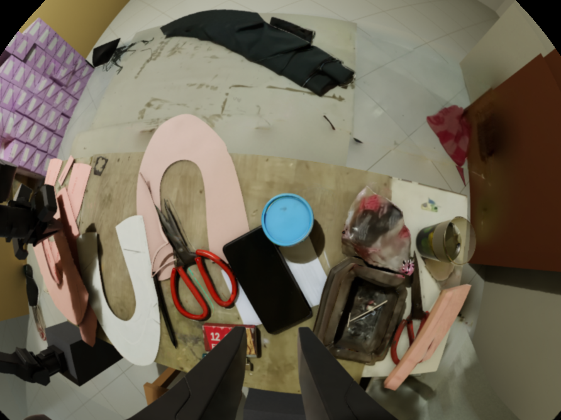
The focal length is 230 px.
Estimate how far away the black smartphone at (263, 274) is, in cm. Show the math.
Actual span ≈ 16.2 cm
Edge pixels: (242, 234), (291, 325)
Span in pixels = √((291 − 242)² + (325 − 234)²) = 103 px
Depth = focal length × actual span / span in pixels = 230 × 16.2 / 103 = 36.2 cm
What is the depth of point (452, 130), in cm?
93.6
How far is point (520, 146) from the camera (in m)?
0.537
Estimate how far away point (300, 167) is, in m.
0.359
